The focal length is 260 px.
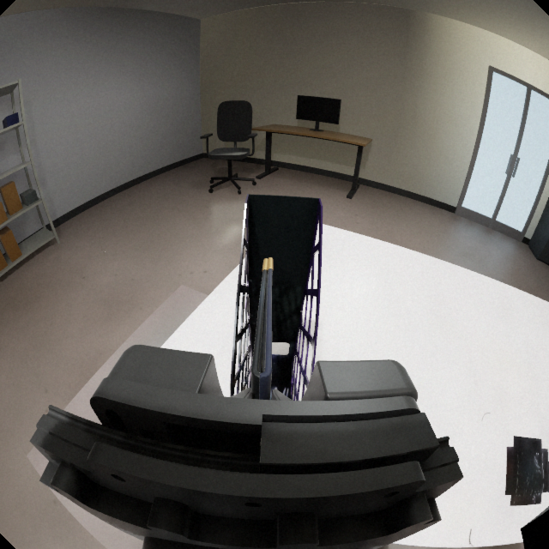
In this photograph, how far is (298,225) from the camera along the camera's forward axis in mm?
270

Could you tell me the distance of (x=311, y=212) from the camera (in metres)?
0.26

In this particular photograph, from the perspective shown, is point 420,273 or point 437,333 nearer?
point 437,333

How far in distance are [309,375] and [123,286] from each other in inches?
67.02

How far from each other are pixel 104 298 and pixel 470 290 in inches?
79.49

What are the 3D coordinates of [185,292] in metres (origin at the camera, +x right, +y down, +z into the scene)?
(-0.588, 0.122, 1.653)

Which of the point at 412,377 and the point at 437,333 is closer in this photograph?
the point at 412,377

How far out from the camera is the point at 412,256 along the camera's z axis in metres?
0.73

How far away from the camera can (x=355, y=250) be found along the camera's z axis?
0.73 meters

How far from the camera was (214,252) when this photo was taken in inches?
79.75

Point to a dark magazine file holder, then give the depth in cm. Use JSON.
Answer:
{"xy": [269, 226], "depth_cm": 27.3}

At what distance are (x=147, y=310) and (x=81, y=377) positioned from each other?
597 millimetres

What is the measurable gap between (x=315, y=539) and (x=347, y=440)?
1.7 centimetres

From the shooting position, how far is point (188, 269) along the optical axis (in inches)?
72.61

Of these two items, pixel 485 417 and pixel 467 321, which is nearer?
pixel 485 417

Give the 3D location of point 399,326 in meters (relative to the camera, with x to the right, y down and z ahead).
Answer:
(0.269, 0.112, 0.509)

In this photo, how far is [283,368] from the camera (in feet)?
1.40

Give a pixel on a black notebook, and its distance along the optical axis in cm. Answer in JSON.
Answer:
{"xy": [264, 312], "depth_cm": 18.8}

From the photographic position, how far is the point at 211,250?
80.44 inches
